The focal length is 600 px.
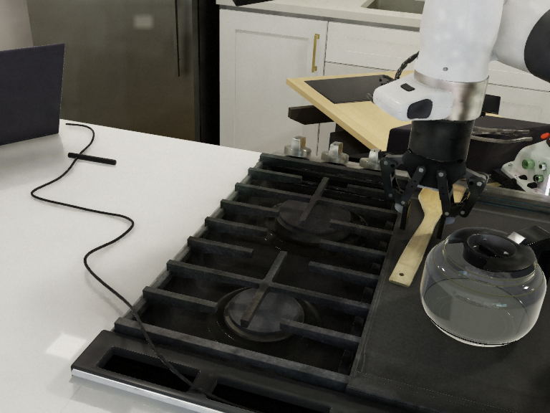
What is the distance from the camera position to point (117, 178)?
1.01 m

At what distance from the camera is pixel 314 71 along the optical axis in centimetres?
245.3

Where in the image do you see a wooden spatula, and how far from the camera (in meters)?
(405,270), 0.761 meters

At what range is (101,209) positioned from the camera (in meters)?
0.92

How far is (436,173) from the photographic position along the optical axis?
782 mm

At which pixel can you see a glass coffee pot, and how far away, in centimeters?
(470,307), 60.9 centimeters

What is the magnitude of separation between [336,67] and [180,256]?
1783 millimetres

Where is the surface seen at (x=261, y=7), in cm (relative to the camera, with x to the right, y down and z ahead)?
(-5.5, -78.7, 239.6)

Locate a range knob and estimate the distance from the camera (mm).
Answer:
(301, 148), 1110 mm

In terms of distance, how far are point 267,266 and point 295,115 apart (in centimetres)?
122.6

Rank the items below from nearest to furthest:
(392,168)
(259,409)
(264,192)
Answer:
(259,409) → (392,168) → (264,192)

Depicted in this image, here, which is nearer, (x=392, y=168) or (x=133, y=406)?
(x=133, y=406)

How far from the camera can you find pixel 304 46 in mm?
2430

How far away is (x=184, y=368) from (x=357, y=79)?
1719mm

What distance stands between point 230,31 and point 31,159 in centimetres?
158.5

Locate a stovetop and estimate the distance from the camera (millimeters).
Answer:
(336, 383), 590 millimeters

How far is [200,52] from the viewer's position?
250.3 centimetres

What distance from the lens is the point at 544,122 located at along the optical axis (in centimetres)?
225.6

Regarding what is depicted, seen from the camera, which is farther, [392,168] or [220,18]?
[220,18]

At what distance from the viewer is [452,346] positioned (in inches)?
25.44

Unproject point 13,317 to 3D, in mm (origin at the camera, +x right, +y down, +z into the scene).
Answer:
(-301, 128, 697)
